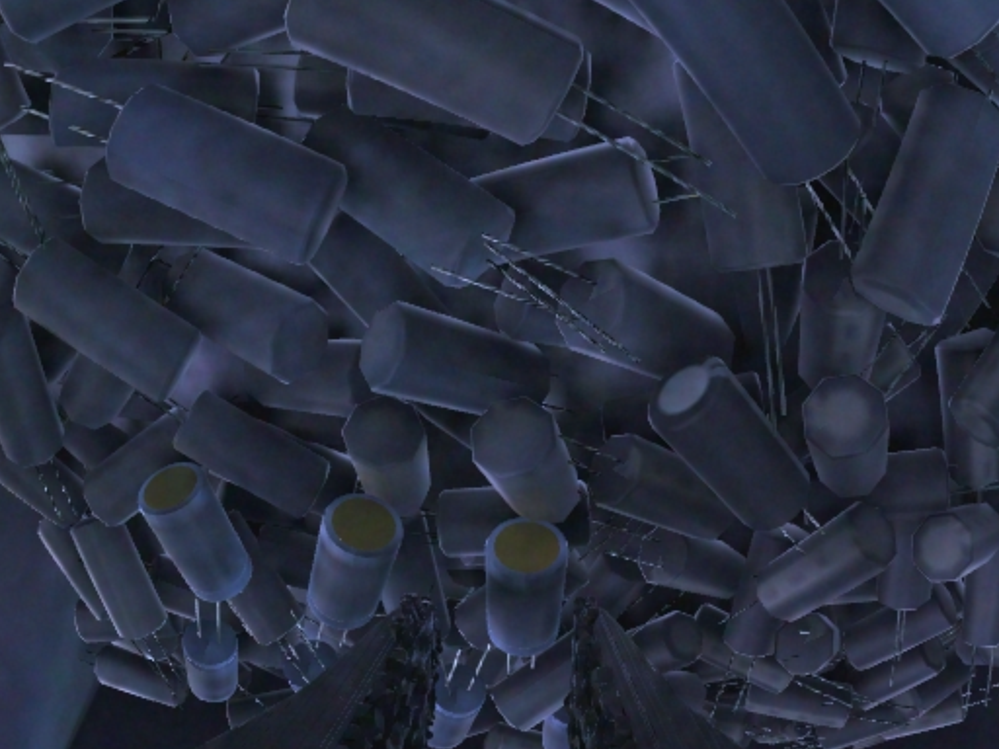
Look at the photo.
(1) If I'm the end effector, what's the offset to the spot at column 828, row 636 from my fingertips? I need it in centimetres. Round it.
Solution: right: 6 cm, then down: 1 cm, then forward: 1 cm
(2) What's the distance from the claw tips to the spot at column 449, row 601? I need it in centimetres. Round it.
Solution: 4 cm
